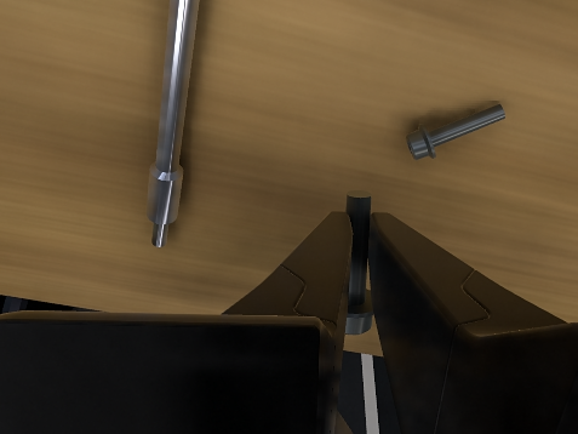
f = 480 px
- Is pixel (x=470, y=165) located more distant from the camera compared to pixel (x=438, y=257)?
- yes
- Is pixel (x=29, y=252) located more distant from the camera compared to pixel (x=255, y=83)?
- yes
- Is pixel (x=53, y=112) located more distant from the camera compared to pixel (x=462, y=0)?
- yes
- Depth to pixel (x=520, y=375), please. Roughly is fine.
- It's 4cm away.
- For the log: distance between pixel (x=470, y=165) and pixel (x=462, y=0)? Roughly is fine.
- Just about 6cm.
